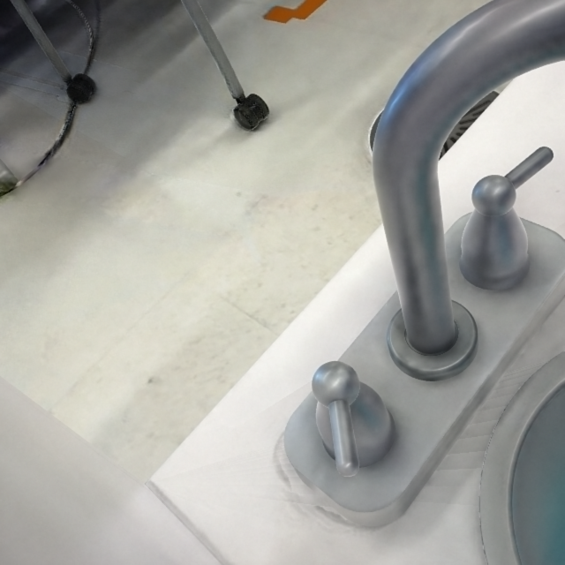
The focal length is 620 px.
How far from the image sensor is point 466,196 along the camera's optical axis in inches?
12.88

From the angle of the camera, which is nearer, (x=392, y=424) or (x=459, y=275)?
(x=392, y=424)

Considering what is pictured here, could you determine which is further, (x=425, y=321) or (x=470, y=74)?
(x=425, y=321)

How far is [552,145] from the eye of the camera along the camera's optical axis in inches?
13.05

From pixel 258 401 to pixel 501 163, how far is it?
182mm

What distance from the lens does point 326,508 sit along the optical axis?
253 mm

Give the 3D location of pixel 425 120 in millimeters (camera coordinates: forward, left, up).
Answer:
(161, -37, 42)

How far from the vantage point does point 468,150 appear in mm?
346

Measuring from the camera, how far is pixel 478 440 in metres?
0.25

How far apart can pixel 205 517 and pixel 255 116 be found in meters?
0.94

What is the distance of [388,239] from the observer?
20.5cm

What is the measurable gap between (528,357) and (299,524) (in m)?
0.12

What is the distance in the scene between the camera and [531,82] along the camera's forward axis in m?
0.36

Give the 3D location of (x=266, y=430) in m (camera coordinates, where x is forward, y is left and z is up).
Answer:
(0.280, 0.007, -0.067)

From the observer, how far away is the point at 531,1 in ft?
0.47

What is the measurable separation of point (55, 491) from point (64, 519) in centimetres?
1.4

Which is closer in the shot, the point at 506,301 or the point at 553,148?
the point at 506,301
